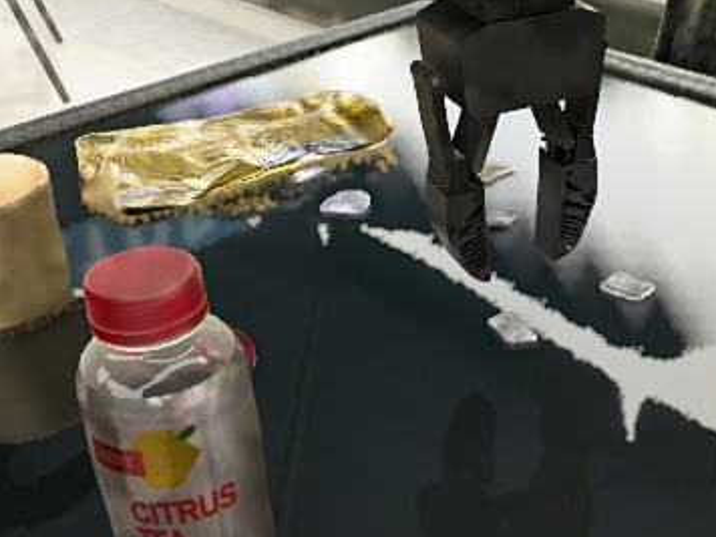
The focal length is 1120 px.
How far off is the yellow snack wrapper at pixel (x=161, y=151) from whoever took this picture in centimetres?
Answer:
86.7 cm
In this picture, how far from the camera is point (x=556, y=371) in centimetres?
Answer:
61.5 cm
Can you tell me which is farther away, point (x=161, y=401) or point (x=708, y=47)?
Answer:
point (x=708, y=47)
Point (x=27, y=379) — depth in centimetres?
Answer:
65.4 cm
